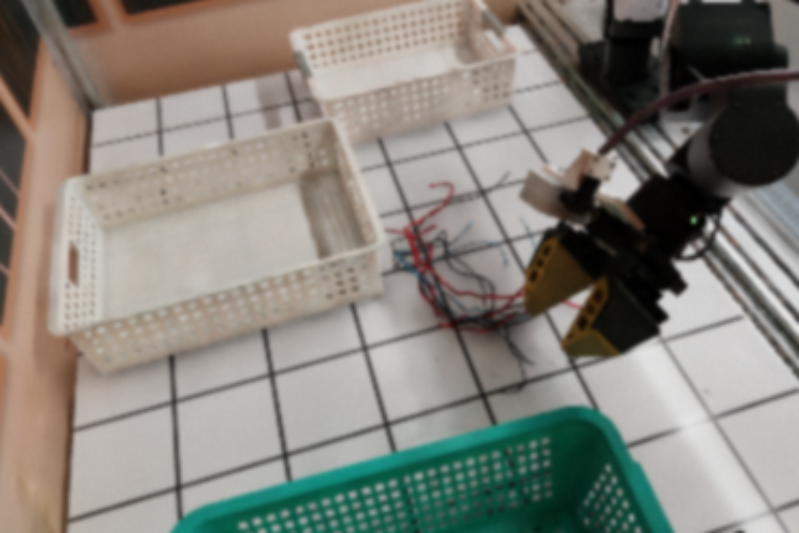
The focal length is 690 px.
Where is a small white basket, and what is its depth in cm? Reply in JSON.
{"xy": [379, 102], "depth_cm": 93.1}
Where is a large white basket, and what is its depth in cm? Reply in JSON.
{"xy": [318, 263], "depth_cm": 70.3}
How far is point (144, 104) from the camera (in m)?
1.07
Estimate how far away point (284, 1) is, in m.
1.09
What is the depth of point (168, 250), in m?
0.84
